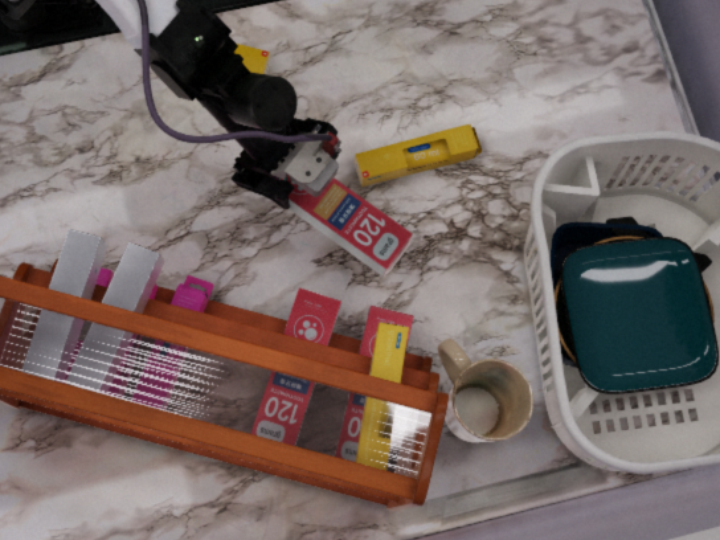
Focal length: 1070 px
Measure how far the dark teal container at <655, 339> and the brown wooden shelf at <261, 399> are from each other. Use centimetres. 53 cm
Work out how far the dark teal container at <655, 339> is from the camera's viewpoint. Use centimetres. 133 cm
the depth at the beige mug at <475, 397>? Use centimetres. 136 cm
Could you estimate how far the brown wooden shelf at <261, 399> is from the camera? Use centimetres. 106 cm
